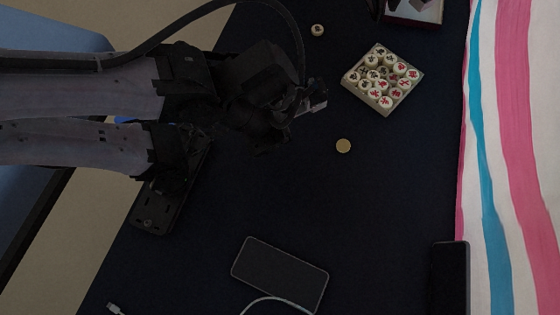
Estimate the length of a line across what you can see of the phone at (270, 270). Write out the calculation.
True span ≈ 15.3 cm
Edge pixels: (238, 254), (322, 295)
Apparent span = √((322 - 238)² + (295 - 254)²) = 93 px
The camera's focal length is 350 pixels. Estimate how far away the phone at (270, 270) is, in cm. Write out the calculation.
Distance from the camera = focal length × true span / apparent span = 350 × 15.3 / 93 = 57.6 cm
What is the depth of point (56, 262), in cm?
131.6
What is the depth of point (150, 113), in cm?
36.7
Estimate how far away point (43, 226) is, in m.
1.37
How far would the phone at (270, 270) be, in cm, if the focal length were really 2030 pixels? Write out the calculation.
Distance from the camera = focal length × true span / apparent span = 2030 × 15.3 / 93 = 334.0 cm
